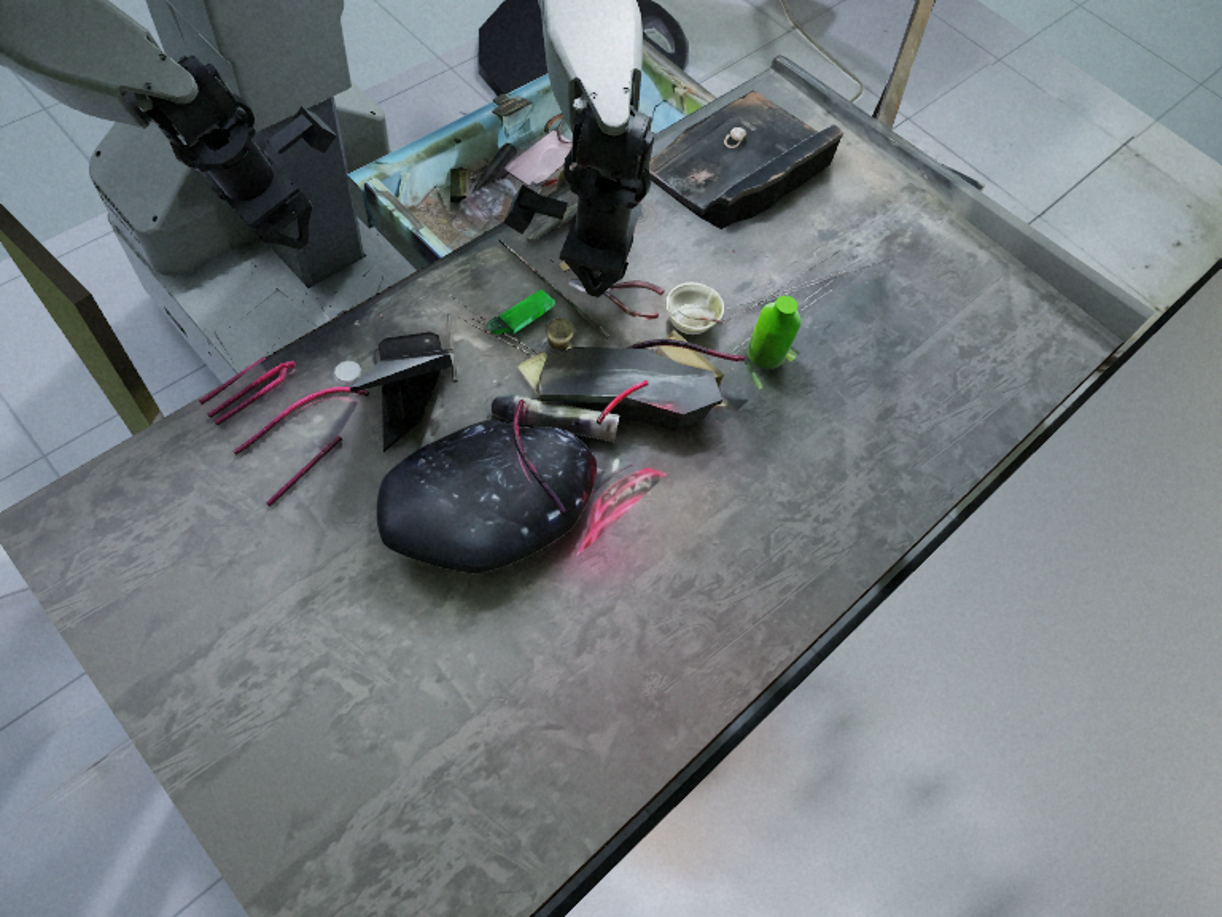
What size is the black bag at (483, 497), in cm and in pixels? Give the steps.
Actual size ≈ 22.8 cm
Opposite edges: (383, 544), (589, 449)
Apparent size = √((589 − 383)² + (544 − 449)²) = 227 px
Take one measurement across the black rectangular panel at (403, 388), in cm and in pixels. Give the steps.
Actual size ≈ 7.2 cm
Opposite edges: (372, 367), (427, 404)
Apparent size = √((427 − 372)² + (404 − 367)²) = 66 px
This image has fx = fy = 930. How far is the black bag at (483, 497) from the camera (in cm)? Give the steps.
Distance from the camera = focal length × actual size ÷ apparent size = 930 × 22.8 ÷ 227 = 93.4 cm
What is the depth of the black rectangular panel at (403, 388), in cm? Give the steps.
Distance from the camera = focal length × actual size ÷ apparent size = 930 × 7.2 ÷ 66 = 101.5 cm
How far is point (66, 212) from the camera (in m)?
1.95
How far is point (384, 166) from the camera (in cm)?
121.4
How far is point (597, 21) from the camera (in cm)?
86.8
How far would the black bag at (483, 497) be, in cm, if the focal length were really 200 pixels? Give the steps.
Distance from the camera = focal length × actual size ÷ apparent size = 200 × 22.8 ÷ 227 = 20.1 cm
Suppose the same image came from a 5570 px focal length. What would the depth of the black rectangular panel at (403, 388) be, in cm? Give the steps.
Distance from the camera = focal length × actual size ÷ apparent size = 5570 × 7.2 ÷ 66 = 607.6 cm
